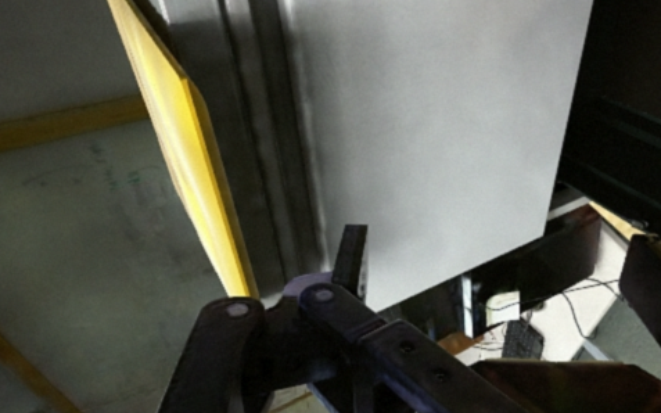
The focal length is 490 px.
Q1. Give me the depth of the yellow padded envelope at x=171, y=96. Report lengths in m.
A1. About 0.23 m from the camera.

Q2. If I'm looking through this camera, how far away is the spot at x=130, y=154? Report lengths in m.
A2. Somewhere near 1.19 m.

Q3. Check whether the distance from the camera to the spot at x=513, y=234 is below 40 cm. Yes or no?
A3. no

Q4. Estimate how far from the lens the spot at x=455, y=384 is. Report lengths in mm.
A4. The spot at x=455, y=384 sits about 78 mm away.

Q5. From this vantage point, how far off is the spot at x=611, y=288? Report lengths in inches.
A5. 44 in from the camera.

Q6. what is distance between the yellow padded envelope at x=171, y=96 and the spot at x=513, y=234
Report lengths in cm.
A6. I'd say 39 cm.

